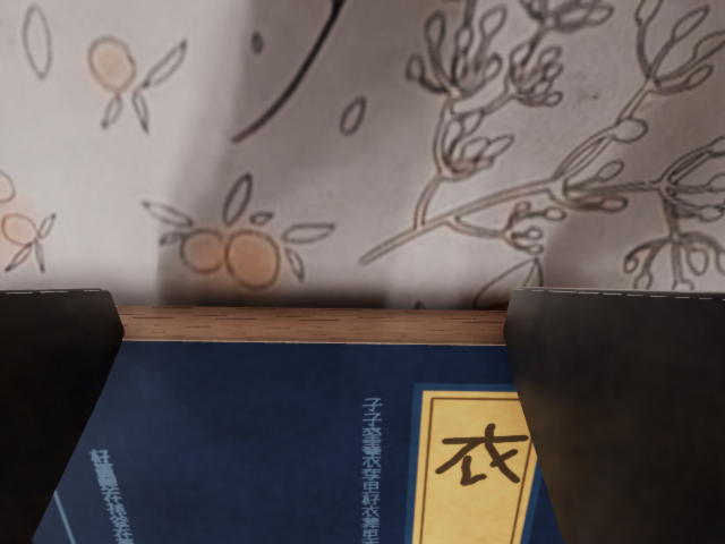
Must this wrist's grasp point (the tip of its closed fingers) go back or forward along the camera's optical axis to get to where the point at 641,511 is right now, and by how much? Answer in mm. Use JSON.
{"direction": "back", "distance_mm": 50}

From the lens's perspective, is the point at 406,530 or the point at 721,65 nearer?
the point at 721,65

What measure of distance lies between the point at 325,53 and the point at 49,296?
58mm

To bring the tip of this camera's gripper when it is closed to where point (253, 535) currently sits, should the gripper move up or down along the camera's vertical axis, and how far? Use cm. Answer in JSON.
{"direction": "down", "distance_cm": 5.6}

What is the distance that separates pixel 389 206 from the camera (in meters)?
0.12

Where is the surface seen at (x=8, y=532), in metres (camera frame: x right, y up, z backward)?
(-0.048, -0.035, -0.082)

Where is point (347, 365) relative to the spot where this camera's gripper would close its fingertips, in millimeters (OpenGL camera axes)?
(6, -11, -4)

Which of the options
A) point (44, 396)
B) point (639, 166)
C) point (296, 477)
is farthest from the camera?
point (296, 477)

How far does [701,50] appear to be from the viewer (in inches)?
3.95

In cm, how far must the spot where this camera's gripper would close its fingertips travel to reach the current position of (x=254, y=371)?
1.8

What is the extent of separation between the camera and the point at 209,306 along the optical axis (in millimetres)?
128

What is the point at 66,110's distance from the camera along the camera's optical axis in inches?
4.22

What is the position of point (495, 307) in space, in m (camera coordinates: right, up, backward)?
(0.028, -0.007, -0.126)

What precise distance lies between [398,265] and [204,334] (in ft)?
0.13

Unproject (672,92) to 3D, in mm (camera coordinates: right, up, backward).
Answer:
(53, 31, -104)

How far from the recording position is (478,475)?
0.437 feet

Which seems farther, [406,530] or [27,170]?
[406,530]

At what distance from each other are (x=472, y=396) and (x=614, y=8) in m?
0.07

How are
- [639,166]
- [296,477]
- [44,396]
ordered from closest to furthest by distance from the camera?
[44,396] < [639,166] < [296,477]

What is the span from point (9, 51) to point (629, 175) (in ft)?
0.36

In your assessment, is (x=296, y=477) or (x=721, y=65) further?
(x=296, y=477)

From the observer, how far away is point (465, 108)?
4.17 inches

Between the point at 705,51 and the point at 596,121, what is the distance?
20 millimetres

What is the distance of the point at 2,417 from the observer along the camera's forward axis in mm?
80

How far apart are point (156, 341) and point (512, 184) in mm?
73

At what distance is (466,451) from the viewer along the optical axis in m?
0.13

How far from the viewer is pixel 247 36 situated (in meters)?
0.10
